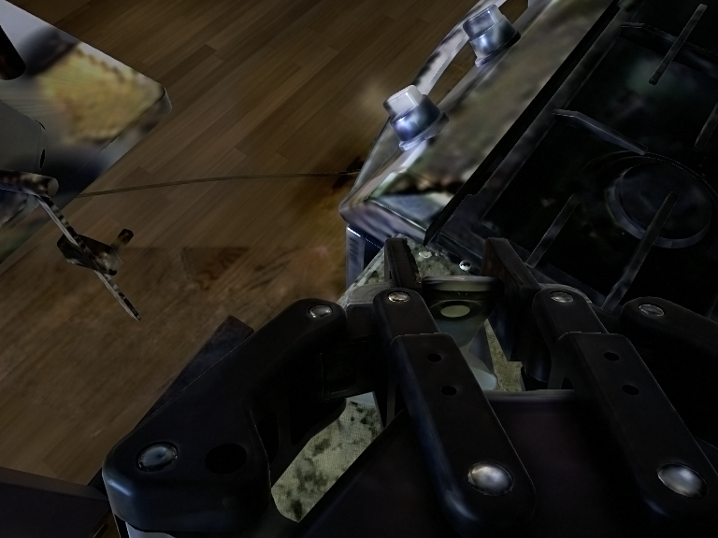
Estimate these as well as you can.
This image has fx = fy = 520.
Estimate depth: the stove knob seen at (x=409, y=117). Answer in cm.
The stove knob seen at (x=409, y=117) sits about 43.7 cm away.

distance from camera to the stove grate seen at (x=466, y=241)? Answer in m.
Close to 0.382 m.

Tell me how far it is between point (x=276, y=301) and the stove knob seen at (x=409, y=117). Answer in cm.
It comes to 99.3 cm.

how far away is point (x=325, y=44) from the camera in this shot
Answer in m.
1.841 m or so.

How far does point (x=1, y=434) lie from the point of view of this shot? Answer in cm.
Its depth is about 119.8 cm.

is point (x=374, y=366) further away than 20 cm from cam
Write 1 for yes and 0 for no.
0

